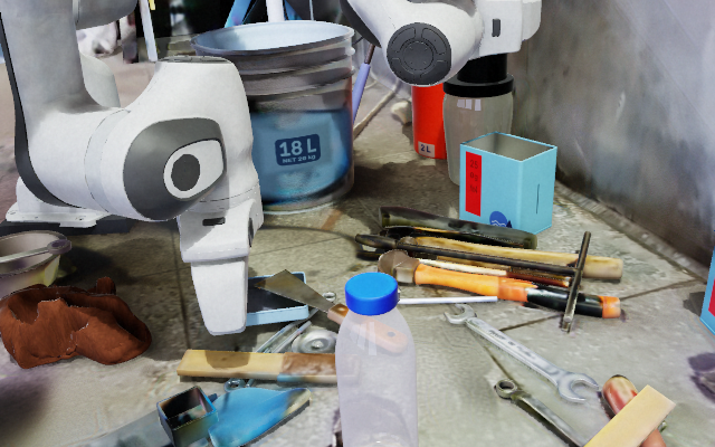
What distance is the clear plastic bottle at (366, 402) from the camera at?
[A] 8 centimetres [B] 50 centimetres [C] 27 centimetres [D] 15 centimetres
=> [B]
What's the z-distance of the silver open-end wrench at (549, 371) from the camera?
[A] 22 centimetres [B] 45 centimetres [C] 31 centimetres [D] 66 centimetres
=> [D]
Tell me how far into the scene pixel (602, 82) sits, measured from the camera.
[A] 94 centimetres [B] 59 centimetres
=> [A]
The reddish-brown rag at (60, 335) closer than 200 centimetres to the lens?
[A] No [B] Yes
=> [B]
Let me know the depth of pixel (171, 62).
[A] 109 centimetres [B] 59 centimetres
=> [B]
